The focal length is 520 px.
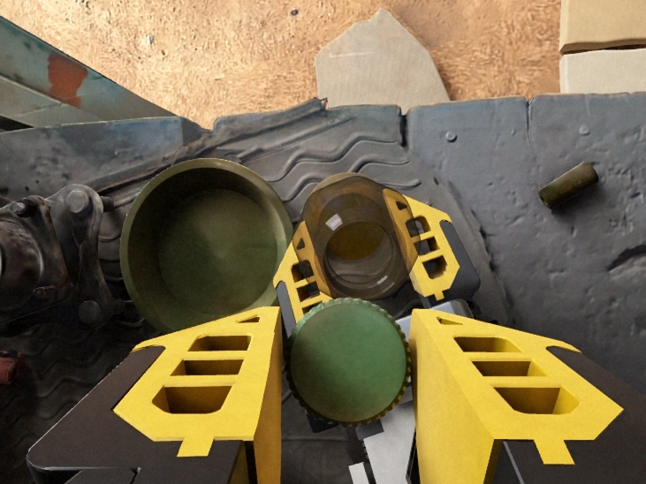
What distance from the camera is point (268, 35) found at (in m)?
1.497

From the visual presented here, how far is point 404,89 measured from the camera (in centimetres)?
134.6

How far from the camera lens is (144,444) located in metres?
0.063

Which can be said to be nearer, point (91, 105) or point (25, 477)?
point (25, 477)

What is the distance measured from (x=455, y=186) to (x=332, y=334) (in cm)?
27.2

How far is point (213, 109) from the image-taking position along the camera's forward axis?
152.9 cm

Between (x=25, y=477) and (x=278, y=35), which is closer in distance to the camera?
(x=25, y=477)

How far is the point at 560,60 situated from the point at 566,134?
1.080 m

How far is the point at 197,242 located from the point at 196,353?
31.5 cm

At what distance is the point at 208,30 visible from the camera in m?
1.536

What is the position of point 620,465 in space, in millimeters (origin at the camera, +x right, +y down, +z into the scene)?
(34, 26, 61)

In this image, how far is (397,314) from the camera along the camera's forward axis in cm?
37.2

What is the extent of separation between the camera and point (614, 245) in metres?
0.347

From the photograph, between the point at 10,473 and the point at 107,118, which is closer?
the point at 10,473

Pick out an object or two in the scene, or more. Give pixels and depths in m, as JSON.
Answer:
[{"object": "plastic bottle", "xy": [350, 222], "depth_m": 0.168}, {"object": "cylindrical bushing", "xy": [583, 175], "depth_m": 0.335}, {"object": "metal rod assembly", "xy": [25, 285], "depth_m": 0.344}]

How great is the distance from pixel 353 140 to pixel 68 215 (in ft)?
0.708

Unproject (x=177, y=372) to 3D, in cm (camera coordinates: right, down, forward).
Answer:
(-2.4, 2.2, 8.6)

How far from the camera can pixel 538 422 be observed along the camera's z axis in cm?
6.8
